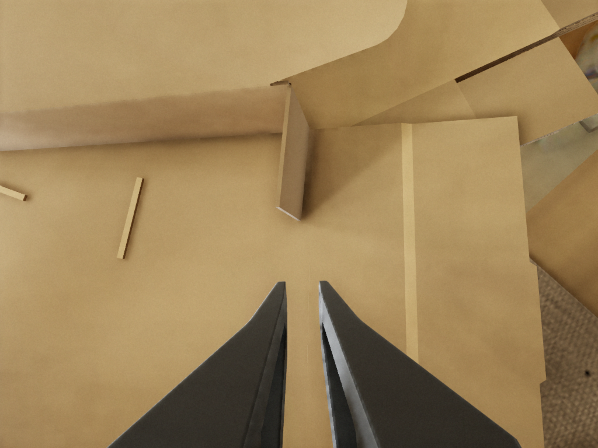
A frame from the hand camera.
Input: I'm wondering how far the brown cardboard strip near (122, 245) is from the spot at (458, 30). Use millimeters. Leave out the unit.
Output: 230
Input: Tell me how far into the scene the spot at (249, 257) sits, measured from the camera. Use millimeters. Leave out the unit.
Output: 174
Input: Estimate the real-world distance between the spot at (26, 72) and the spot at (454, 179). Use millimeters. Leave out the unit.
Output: 211
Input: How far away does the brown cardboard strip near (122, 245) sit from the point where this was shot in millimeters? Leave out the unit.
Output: 190
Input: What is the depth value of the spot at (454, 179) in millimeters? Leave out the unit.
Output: 157
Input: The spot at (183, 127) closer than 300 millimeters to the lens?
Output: yes
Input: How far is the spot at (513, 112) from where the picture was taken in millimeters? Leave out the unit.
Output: 159
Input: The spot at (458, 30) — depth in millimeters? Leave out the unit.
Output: 171
